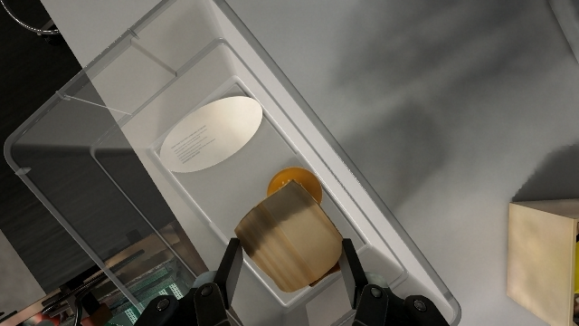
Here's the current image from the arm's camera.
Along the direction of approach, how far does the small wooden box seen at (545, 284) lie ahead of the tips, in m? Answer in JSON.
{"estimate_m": 0.046}

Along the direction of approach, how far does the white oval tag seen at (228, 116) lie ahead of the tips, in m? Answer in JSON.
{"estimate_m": 0.131}

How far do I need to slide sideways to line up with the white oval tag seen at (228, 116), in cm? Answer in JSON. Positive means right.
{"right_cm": -7.8}

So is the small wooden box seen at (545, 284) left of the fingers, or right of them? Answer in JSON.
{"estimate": "right"}

